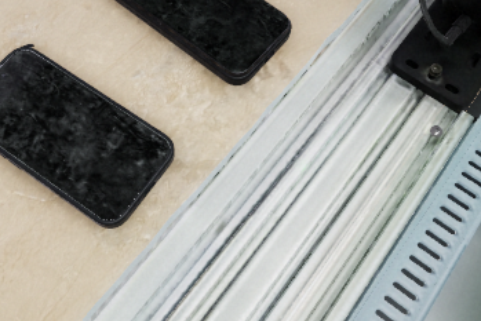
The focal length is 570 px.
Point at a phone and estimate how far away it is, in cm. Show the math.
Location: (90, 157)
Endpoints: (34, 172), (92, 91)
Span in the image = √((92 − 34)² + (172 − 91)²) = 100 px
Actual span ≈ 7.1 cm
Depth = focal length × actual span / span in the image = 570 × 7.1 / 100 = 40.5 cm
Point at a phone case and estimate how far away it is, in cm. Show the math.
Location: (22, 166)
Endpoints: (33, 177), (96, 89)
Span in the image = √((96 − 33)² + (177 − 89)²) = 108 px
Actual span ≈ 7.7 cm
Depth = focal length × actual span / span in the image = 570 × 7.7 / 108 = 40.6 cm
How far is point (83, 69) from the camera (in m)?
0.446
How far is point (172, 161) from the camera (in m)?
0.412
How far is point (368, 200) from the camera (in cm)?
40.6
